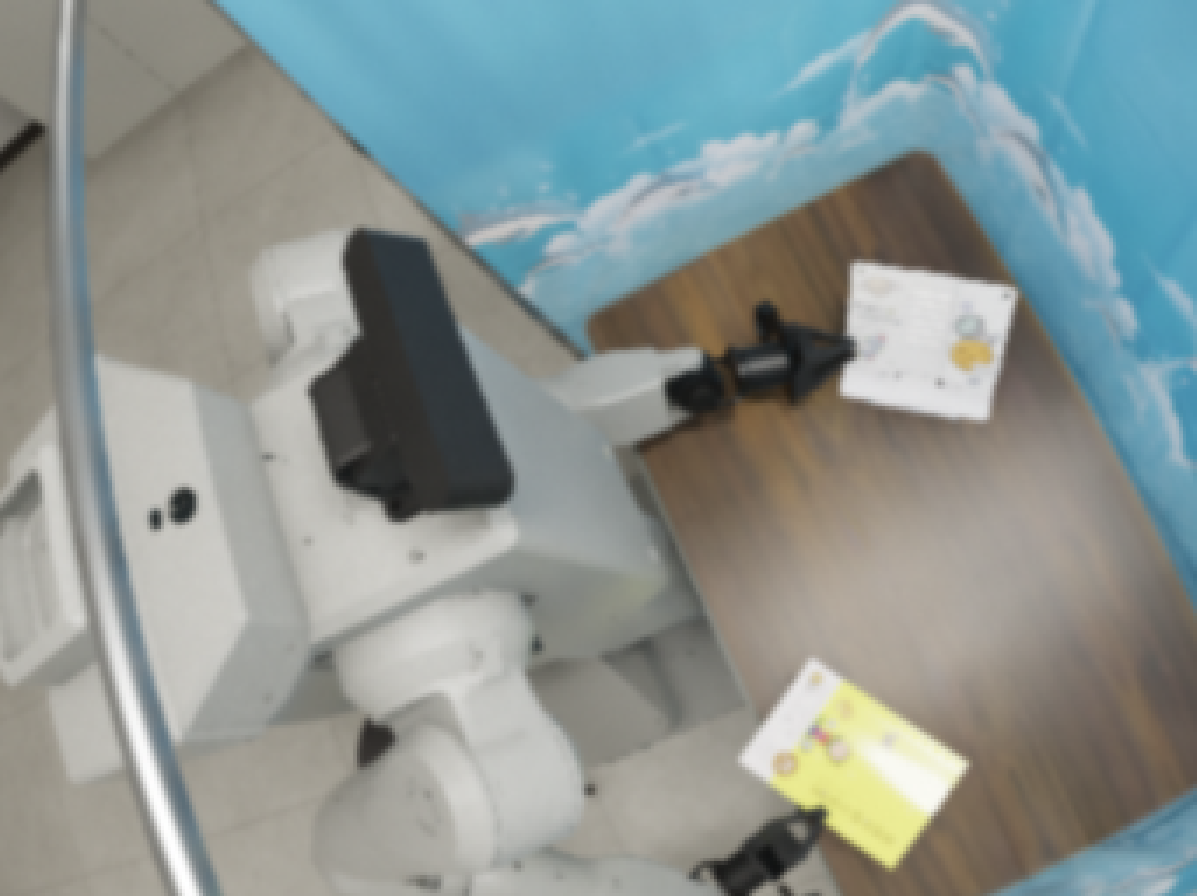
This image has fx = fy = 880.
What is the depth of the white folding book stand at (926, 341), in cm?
119.2
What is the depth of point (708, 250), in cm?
131.7
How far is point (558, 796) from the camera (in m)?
0.56
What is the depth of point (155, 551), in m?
0.47
